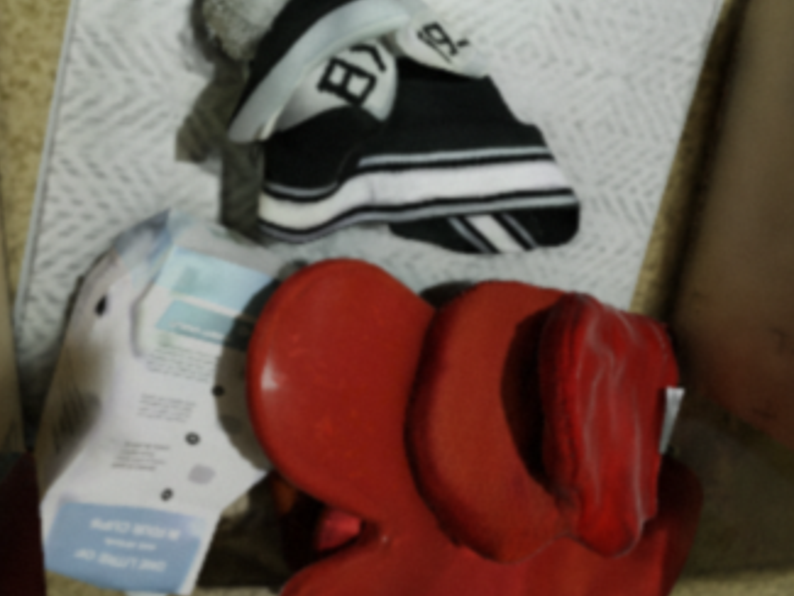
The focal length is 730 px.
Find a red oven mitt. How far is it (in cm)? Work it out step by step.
Location: (516, 392)
Edge pixels: (507, 564), (568, 293)
Size in pixels = √((568 − 507)² + (564 − 293)²) = 278 px
Real size ≈ 14.0 cm
Distance from the camera = focal length × real size ÷ size in pixels = 730 × 14.0 ÷ 278 = 36.8 cm
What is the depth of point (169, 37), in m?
0.37
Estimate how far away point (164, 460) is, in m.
0.36
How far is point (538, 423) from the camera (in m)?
0.38
